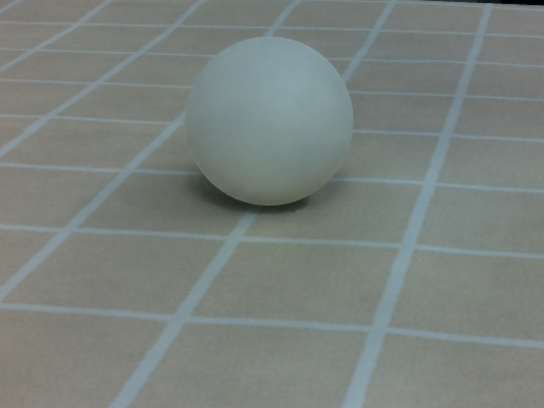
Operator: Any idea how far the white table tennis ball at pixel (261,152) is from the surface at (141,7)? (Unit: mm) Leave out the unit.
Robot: 281
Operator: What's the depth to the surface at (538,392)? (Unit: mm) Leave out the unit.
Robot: 252
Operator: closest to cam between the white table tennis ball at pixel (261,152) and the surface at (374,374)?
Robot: surface at (374,374)
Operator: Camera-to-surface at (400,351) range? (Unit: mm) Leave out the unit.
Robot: 267
